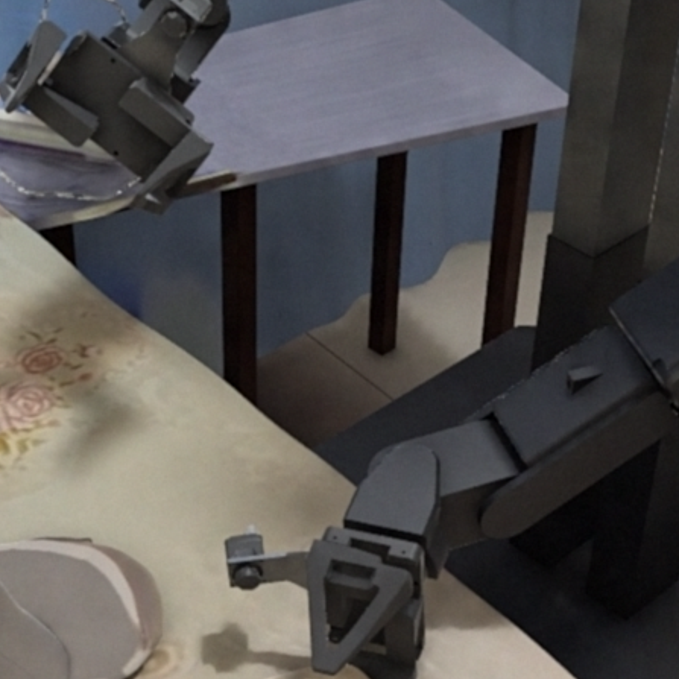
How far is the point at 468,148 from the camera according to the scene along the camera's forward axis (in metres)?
2.475

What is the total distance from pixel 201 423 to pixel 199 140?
0.779 feet

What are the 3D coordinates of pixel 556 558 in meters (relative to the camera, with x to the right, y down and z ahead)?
(0.205, 0.207, 1.660)

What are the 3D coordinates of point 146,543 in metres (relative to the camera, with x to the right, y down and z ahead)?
(-0.139, 0.147, 1.271)

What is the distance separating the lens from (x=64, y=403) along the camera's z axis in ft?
4.587

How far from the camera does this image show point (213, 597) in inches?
48.35

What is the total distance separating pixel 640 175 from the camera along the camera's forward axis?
1.450m

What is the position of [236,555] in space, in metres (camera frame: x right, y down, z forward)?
(-0.067, 0.141, 1.151)

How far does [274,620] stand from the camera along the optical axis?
3.976 ft

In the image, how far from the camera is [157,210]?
4.203ft

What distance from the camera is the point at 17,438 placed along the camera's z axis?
136.2cm

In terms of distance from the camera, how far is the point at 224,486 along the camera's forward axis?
4.343ft

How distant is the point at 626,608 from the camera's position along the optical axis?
159.9cm
